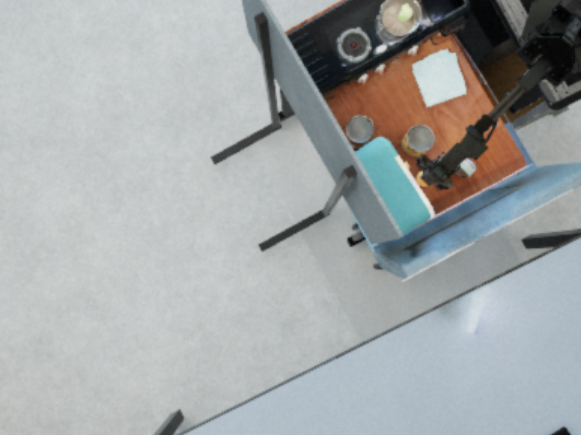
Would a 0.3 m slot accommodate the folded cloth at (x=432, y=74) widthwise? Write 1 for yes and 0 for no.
1
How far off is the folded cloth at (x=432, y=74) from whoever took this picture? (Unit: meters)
1.44
